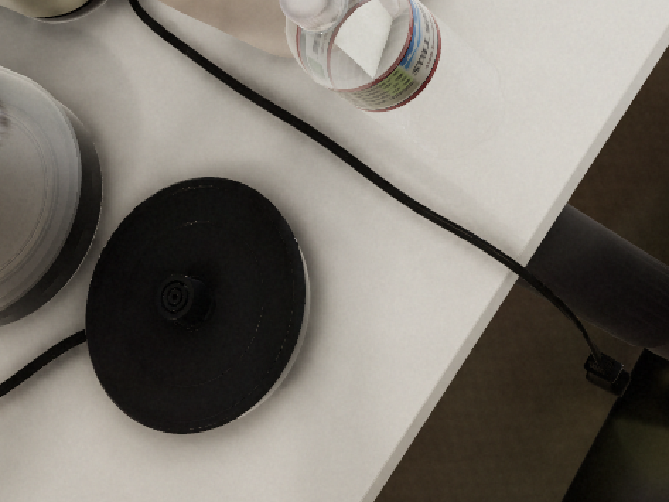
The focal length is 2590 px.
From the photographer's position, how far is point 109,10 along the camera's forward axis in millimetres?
1537

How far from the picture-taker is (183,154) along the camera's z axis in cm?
149.3

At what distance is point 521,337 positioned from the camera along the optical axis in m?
2.190

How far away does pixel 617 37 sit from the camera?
4.575ft

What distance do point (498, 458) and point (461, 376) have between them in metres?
0.079

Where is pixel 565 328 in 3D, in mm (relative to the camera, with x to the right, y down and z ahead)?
(193, 65, 2175)

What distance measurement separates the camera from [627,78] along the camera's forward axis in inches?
54.59

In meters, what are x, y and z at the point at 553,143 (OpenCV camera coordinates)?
(0.118, -0.058, 1.396)

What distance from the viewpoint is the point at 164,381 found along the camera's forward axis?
4.738 feet

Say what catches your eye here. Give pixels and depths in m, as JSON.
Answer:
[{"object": "bottle", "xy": [400, 57], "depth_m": 1.285}]

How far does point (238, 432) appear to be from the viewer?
1437 millimetres

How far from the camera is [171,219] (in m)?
1.464

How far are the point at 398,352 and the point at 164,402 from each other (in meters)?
0.136
